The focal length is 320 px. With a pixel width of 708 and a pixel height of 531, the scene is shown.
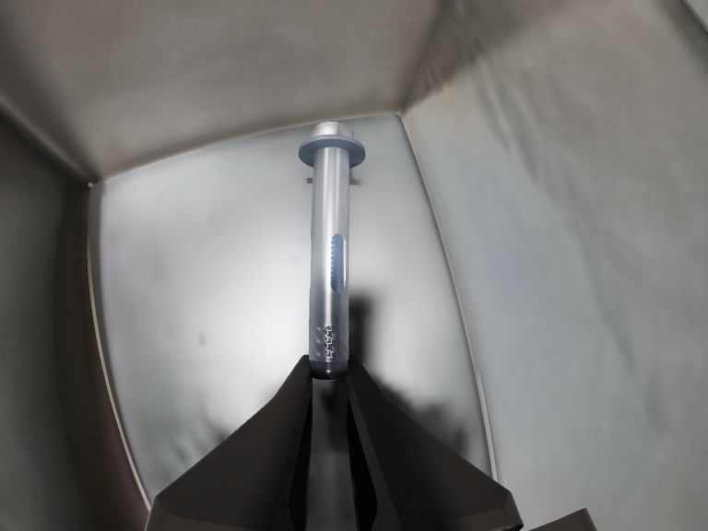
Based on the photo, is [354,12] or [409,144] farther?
[409,144]

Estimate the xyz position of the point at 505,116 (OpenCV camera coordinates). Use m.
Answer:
(0.045, -0.044, 0.080)

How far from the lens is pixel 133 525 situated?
8.2 centimetres

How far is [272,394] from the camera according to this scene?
0.384 ft

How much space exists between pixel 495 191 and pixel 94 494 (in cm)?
18.5

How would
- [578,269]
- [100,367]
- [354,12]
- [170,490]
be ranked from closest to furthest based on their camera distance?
[170,490], [578,269], [354,12], [100,367]

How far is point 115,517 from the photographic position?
0.248 ft

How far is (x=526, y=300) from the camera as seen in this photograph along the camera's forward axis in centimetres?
8.9

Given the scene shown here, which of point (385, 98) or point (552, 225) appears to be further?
point (385, 98)

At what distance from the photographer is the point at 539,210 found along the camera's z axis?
7.7 cm

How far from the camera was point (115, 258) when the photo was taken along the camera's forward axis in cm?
12.1

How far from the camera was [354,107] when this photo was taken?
5.48 inches

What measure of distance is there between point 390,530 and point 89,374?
13.5cm

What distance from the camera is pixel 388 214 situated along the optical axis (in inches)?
5.34

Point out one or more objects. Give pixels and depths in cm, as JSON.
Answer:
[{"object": "silver metal hardware", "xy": [354, 148], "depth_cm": 10.5}, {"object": "silver sleeve", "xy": [333, 176], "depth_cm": 10.2}, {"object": "bolt", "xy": [316, 370], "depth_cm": 9.3}]

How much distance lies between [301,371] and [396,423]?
0.036 m

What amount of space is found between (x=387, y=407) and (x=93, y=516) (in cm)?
12.2

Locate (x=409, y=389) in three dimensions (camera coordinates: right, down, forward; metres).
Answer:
(0.023, 0.050, 0.122)
